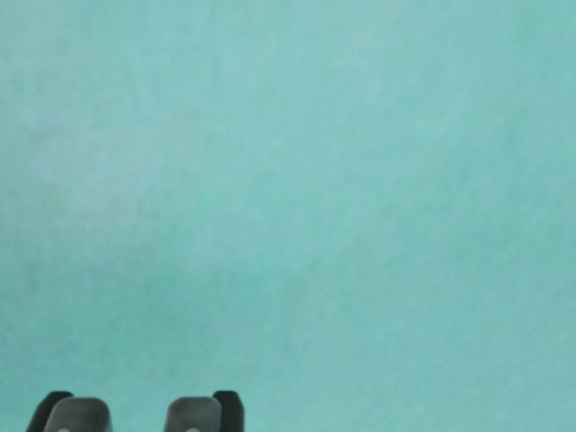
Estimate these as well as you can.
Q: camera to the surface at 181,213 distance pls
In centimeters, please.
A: Roughly 18.9 centimeters from the viewpoint.
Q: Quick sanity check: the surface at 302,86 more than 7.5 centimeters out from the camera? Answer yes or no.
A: yes
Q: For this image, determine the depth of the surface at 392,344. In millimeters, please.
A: Somewhere near 212 millimeters.
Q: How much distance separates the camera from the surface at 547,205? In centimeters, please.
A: Approximately 19.0 centimeters.
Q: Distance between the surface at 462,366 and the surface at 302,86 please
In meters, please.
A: The distance is about 0.104 meters.
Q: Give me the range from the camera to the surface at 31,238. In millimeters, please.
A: That's 191 millimeters.
